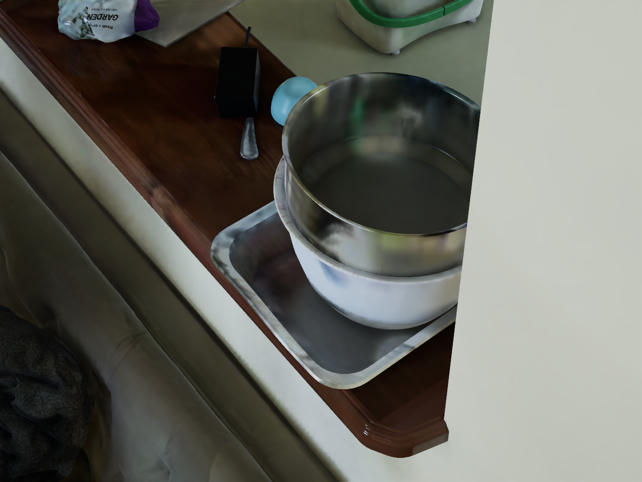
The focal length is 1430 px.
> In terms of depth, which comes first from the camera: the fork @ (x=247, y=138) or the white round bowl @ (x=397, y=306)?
Closer: the white round bowl
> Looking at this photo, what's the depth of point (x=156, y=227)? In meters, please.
Its depth is about 2.09 m.
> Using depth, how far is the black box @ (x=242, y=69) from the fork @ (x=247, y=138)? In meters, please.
Roughly 0.09 m.
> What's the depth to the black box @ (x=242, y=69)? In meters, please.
Maybe 1.84 m.
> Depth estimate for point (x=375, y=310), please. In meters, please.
Roughly 1.54 m from the viewpoint.
